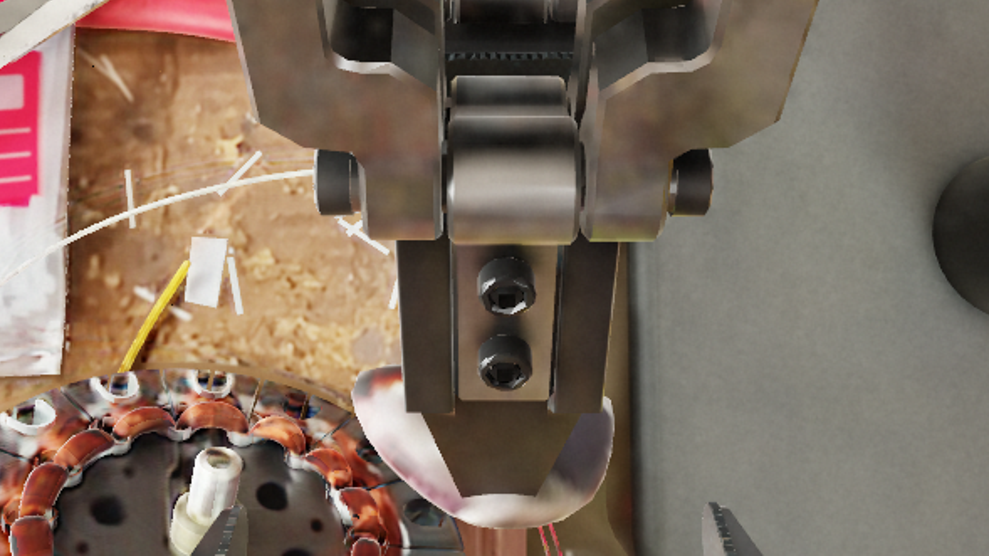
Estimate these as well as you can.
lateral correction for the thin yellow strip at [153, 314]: left
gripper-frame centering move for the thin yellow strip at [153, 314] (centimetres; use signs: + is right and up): [-10, -10]
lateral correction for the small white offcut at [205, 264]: left
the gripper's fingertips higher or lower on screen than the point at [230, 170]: lower
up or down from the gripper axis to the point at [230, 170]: down
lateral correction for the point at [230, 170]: left
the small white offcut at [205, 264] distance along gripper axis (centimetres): 19
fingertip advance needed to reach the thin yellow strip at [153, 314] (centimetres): 18
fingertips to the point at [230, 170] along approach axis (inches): 8
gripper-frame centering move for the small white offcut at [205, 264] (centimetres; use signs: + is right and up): [-8, -9]
